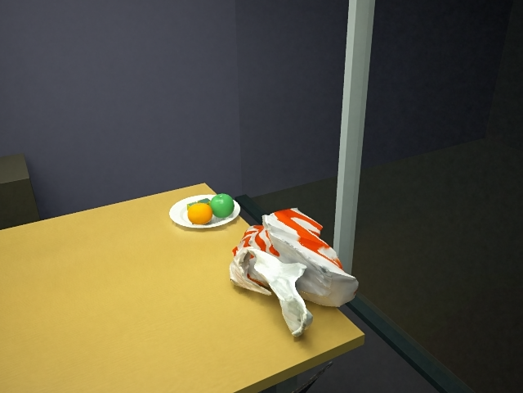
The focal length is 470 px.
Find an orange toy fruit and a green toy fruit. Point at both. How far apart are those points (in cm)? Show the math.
Orange toy fruit: pixel (197, 211), depth ≈ 142.6 cm
Green toy fruit: pixel (222, 203), depth ≈ 145.6 cm
Gap in the image plane ≈ 7.8 cm
Depth gap = 145.6 - 142.6 = 3.0 cm
Total distance = √(gap in the image plane² + depth gap²) = √(7.8² + 3.0²) = 8.4 cm
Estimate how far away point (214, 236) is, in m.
1.411
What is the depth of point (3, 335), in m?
1.049
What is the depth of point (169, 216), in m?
1.525
